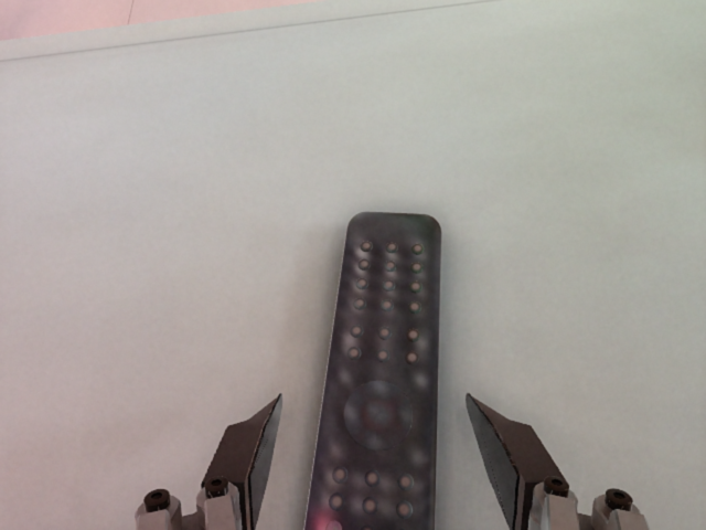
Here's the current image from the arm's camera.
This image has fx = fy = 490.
Operator: Is it the black remote control @ (373, 404) or the surface at (249, 453) that's farther from the camera?
(1) the black remote control @ (373, 404) (2) the surface at (249, 453)
Robot: 1
Operator: Assess if the surface at (300, 213) is at a larger distance from the camera than the surface at (184, 98).
(1) No (2) Yes
Robot: 1
Operator: Tell me the distance between the camera and the surface at (372, 434).
(1) 18 centimeters (2) 9 centimeters
Robot: 1
Operator: Find the depth of the surface at (217, 199).
(1) 60 centimeters (2) 27 centimeters
Robot: 2
Operator: Of the surface at (225, 380) and the surface at (257, 415), which lies nearer to the camera?
(1) the surface at (257, 415) (2) the surface at (225, 380)
Robot: 1
